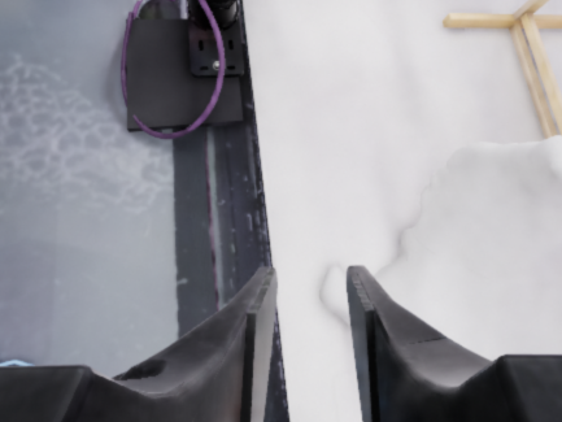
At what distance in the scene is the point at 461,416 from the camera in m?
0.046

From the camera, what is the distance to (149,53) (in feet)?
1.725

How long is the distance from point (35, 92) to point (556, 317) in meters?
0.682

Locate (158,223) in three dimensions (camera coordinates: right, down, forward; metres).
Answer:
(-0.141, 0.000, 0.518)

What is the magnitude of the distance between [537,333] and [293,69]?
453 mm

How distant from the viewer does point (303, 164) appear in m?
0.554

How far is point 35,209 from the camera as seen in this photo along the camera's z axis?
1.654 feet

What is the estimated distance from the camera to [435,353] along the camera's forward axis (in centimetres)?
7.8

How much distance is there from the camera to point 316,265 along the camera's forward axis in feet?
1.776

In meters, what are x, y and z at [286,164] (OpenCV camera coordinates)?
(0.011, -0.077, 0.551)

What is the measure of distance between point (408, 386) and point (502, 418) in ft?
0.122

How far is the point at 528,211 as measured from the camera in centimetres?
38.7

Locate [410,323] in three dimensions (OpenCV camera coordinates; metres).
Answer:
(0.029, 0.022, 0.094)

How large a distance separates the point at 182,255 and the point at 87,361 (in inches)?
5.33

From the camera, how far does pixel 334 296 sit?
508 millimetres

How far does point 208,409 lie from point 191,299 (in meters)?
0.448

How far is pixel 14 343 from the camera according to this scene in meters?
0.490
